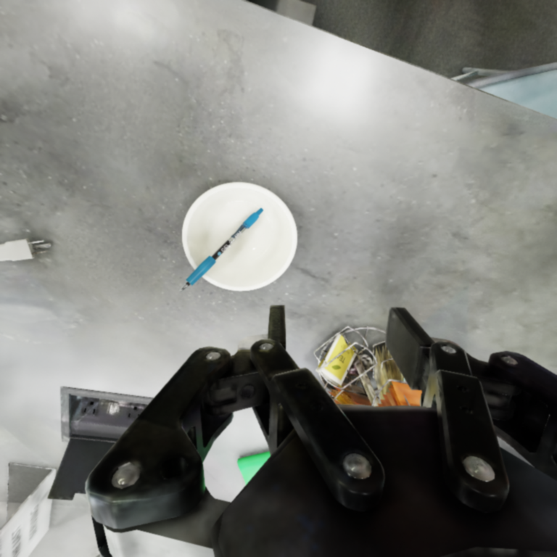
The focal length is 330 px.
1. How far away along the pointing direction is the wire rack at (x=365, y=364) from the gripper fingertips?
322 millimetres.
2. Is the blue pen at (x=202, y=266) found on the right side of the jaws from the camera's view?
No.
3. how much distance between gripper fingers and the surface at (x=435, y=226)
359 millimetres.
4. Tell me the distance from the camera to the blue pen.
384 millimetres.
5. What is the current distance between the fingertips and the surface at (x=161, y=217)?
327 millimetres.
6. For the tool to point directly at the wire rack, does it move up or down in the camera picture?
Down.
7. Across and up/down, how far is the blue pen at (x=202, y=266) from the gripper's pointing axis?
116 millimetres left, 38 millimetres down.
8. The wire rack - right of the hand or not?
Yes.
